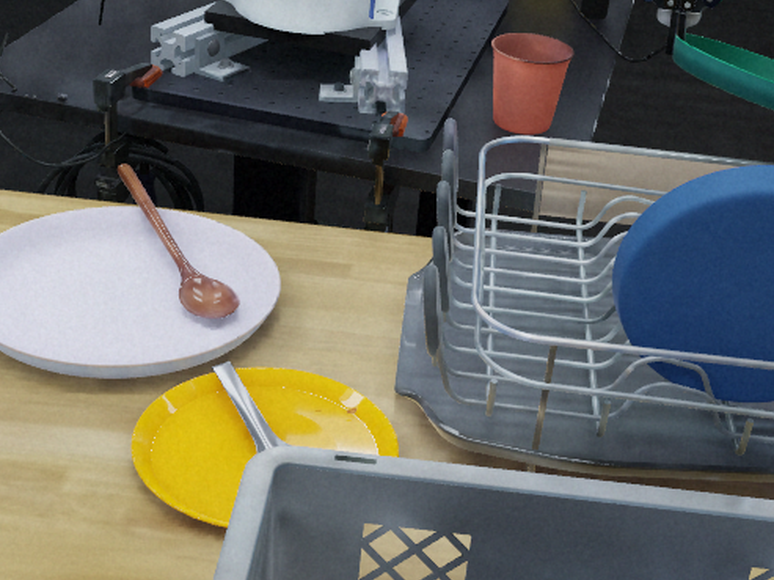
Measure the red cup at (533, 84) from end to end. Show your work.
Actual size ≈ 10.3 cm
Endpoints: (533, 33), (533, 134)
Apparent size = 134 - 33 = 101 px
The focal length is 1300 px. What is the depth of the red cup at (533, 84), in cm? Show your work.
Distance from the camera = focal length * actual size / apparent size = 1300 * 10.3 / 101 = 132.6 cm
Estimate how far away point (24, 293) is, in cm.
101.8
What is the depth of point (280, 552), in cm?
70.8
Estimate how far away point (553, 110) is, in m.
1.268
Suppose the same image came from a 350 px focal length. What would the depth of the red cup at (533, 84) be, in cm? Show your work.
Distance from the camera = focal length * actual size / apparent size = 350 * 10.3 / 101 = 35.7 cm
